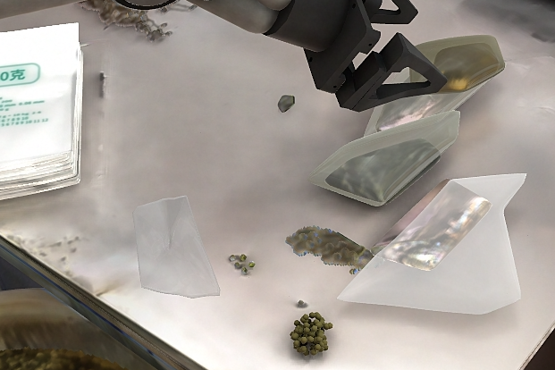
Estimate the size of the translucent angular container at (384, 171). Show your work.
Real span ≈ 11.2 cm
Edges: (323, 187), (453, 144)
Apparent span = √((453 - 323)² + (187 - 144)²) = 137 px
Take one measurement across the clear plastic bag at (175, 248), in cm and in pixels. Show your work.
Real span ≈ 5.0 cm
Edges: (137, 254), (203, 245)
Apparent span = √((203 - 137)² + (254 - 245)²) = 67 px
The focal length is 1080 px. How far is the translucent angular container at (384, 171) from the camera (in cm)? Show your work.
Distance from the camera = focal length · real span / apparent span = 1080 · 11.2 / 137 = 88.3 cm
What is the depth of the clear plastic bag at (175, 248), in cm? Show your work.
Distance from the camera = focal length · real span / apparent span = 1080 · 5.0 / 67 = 80.6 cm
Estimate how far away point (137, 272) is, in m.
0.82
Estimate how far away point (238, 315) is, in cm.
79.2
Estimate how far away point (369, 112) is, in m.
0.92
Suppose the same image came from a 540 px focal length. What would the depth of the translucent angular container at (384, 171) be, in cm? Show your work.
Distance from the camera = focal length · real span / apparent span = 540 · 11.2 / 137 = 44.1 cm
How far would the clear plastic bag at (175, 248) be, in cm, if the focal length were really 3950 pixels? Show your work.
Distance from the camera = focal length · real span / apparent span = 3950 · 5.0 / 67 = 294.8 cm
